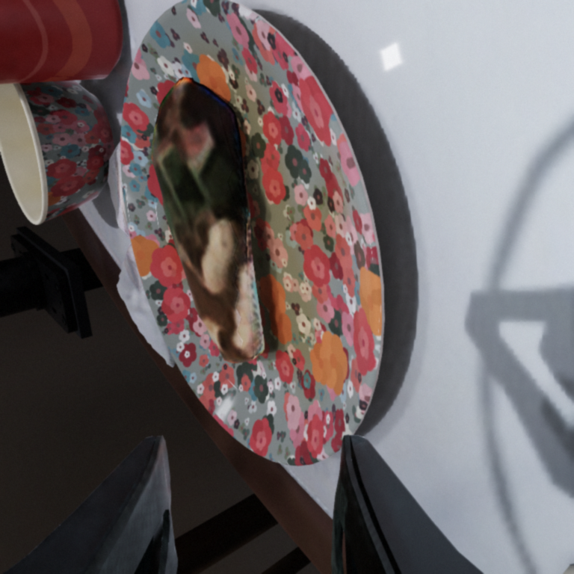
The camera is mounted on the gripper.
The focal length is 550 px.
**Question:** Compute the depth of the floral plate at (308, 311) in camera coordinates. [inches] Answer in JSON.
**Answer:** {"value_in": 9.6}

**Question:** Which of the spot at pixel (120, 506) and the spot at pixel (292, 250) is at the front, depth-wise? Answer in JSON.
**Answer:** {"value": "spot at pixel (120, 506)"}

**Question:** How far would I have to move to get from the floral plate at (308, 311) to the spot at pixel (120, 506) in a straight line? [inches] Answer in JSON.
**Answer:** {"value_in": 6.9}

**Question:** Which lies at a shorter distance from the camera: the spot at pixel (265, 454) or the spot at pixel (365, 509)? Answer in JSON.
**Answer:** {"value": "spot at pixel (365, 509)"}

